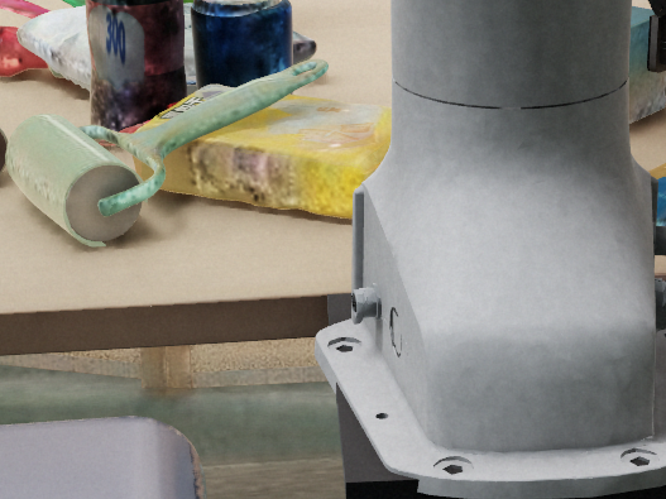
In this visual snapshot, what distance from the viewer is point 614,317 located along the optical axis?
0.847 metres

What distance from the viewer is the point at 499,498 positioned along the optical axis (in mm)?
834

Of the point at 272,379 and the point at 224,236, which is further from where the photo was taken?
the point at 272,379

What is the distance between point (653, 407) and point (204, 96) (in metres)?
0.442

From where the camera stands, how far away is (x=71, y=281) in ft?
3.508

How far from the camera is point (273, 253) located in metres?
1.100

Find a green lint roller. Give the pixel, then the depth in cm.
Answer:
(104, 198), 110.1 cm

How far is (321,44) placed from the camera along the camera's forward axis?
1484 mm

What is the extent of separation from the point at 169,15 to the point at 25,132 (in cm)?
13.3

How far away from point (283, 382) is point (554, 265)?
1.788 meters

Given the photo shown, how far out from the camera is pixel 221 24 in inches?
49.62

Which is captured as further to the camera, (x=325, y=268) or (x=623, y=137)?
(x=325, y=268)

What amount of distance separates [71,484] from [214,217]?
0.376m

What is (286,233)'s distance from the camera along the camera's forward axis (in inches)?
44.41

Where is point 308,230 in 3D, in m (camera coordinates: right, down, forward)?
(-0.014, -0.011, 1.131)

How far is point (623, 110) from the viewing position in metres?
0.905

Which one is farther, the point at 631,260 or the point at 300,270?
the point at 300,270

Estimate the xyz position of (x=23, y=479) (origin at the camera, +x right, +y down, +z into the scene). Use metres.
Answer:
(-0.124, 0.092, 0.801)
